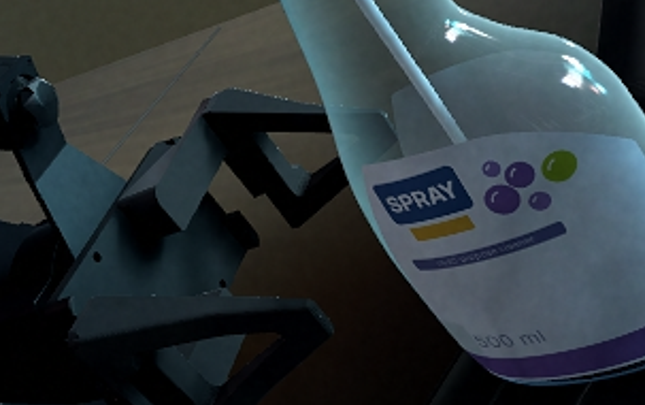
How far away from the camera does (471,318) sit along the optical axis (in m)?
0.28

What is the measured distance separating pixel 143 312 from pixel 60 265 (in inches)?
3.30

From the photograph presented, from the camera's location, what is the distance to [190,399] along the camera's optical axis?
293mm

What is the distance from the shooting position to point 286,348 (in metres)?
0.27

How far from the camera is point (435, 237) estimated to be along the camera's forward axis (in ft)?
0.85

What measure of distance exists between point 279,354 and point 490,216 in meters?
0.08

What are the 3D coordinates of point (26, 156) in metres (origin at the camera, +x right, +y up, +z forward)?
(-0.105, 0.016, 0.313)

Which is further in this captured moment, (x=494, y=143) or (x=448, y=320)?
(x=448, y=320)

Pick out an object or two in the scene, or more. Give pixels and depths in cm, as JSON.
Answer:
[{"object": "clear spray bottle", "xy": [580, 278], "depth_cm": 25.1}]

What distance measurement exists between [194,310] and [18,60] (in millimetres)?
114

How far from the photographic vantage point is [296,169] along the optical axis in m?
0.39

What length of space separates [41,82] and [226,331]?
11.2 cm

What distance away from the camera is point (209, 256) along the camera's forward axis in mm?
377

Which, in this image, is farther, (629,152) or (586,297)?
(586,297)

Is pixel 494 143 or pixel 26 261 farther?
pixel 26 261

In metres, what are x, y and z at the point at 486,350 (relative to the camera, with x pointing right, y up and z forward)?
(0.056, -0.050, 0.289)

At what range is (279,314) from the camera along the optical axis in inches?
10.39

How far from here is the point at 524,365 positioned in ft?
0.93
